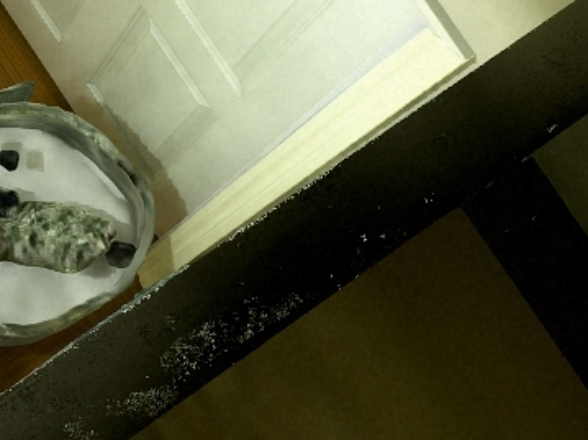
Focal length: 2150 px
How far from the camera would you say the spot at pixel 40,149 is? Answer in a sentence.
Measured from the camera, the spot at pixel 40,149 is 424 centimetres away.
The spot at pixel 470,44 is how far from the camera? Answer in a sentence.
Relative to the camera, the spot at pixel 470,44 sits at a depth of 255 centimetres.
So how far away from us is the spot at pixel 492,213 in this picture? Answer in a sentence.
In camera coordinates, the spot at pixel 492,213 has a depth of 217 centimetres.
how far away is the spot at pixel 113,193 from the camera in this shot
Answer in a sentence.
In this image, the depth of the spot at pixel 113,193 is roughly 428 centimetres.
